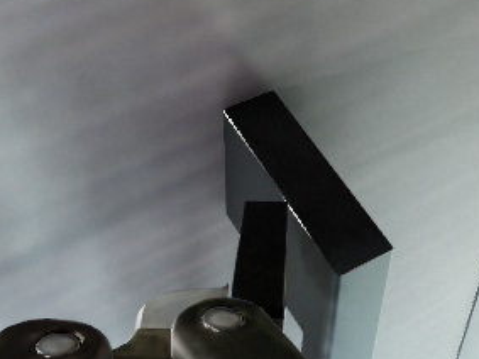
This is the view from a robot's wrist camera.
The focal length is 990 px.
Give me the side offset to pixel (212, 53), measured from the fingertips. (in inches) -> It comes to 1.7 inches left.
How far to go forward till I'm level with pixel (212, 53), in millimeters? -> Approximately 12 millimeters.
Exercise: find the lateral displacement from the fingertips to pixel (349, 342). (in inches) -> Approximately 0.7 inches left.
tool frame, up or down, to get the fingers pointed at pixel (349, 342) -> You'd move down.
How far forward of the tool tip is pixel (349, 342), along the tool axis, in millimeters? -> 6 millimeters more.
